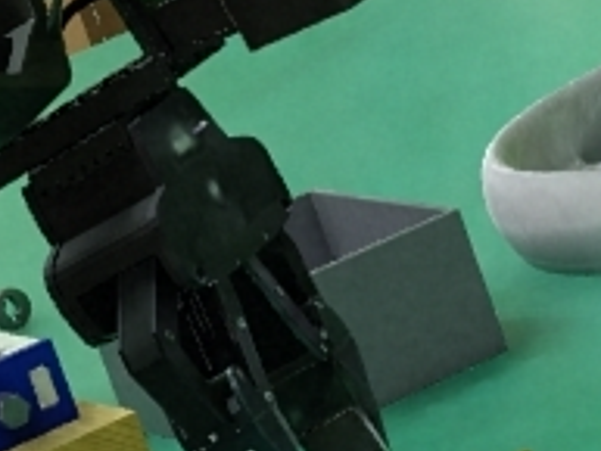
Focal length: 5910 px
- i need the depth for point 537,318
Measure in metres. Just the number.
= 2.40
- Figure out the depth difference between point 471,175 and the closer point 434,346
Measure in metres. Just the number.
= 0.37
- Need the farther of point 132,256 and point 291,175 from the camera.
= point 291,175
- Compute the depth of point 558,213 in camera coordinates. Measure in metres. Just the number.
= 2.42
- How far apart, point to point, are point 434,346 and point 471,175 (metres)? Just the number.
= 0.37
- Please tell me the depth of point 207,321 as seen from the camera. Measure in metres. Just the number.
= 2.03
